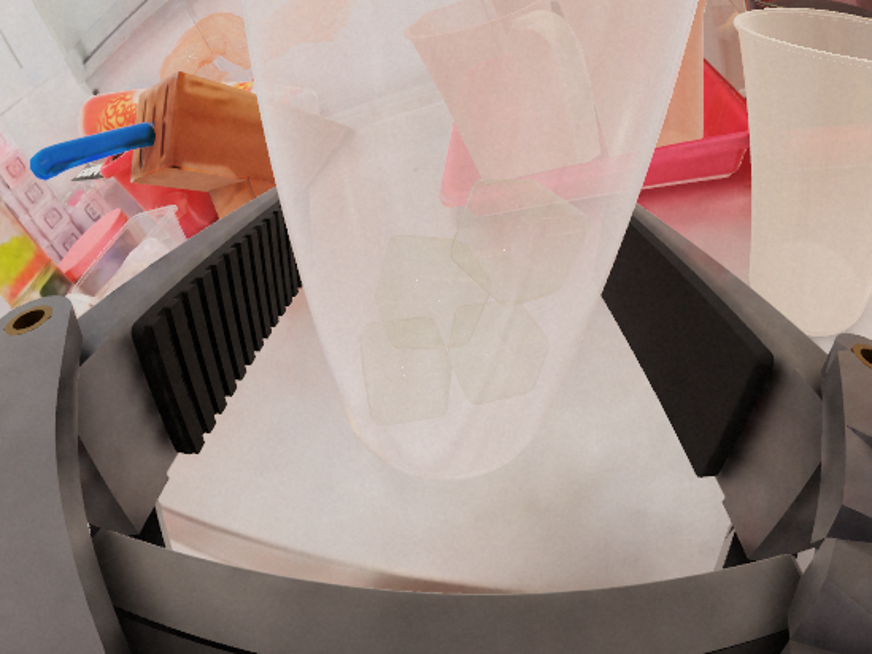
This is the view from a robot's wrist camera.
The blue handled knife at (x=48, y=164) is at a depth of 0.239 metres.
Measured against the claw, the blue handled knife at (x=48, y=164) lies left.
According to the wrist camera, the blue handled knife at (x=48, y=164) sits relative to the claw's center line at 0.015 metres up.
